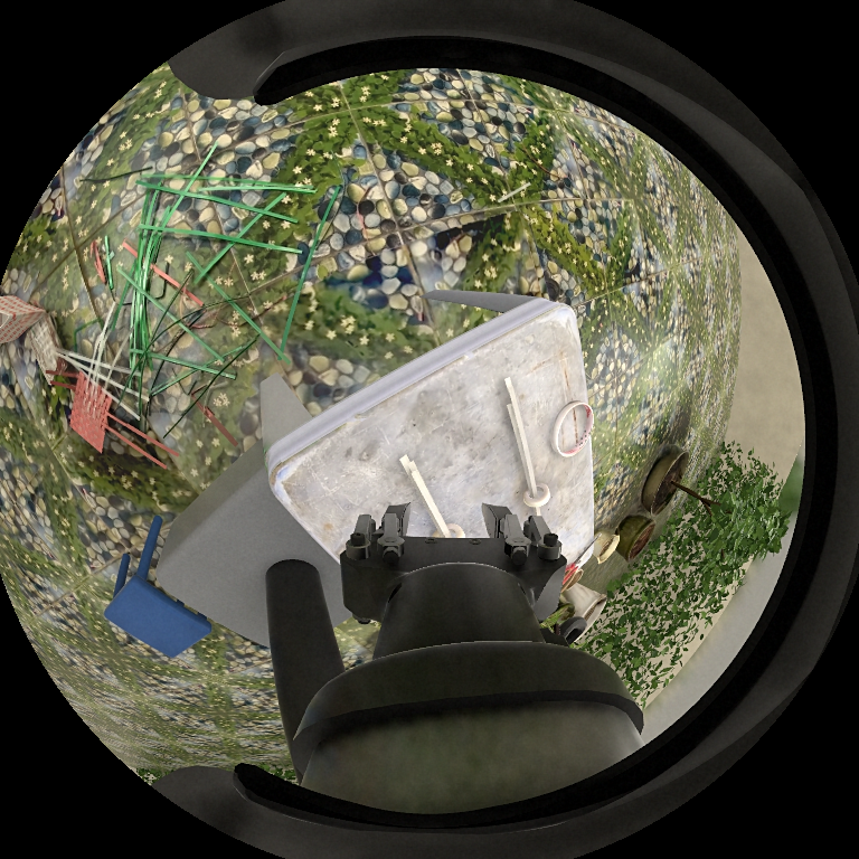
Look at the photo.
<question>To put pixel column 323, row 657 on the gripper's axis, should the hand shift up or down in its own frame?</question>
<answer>Down.</answer>
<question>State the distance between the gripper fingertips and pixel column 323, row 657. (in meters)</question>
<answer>0.400m.</answer>
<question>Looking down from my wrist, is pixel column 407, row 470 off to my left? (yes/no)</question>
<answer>Yes.</answer>
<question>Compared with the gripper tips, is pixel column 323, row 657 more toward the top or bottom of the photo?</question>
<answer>Bottom.</answer>
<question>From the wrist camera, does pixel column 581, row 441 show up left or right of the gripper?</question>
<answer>Right.</answer>
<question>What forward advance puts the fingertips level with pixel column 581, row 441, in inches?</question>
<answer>9.6in.</answer>
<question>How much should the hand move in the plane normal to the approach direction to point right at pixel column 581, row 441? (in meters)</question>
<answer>0.228m to the right and 0.028m up.</answer>
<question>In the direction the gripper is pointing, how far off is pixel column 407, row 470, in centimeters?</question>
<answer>9.8cm.</answer>
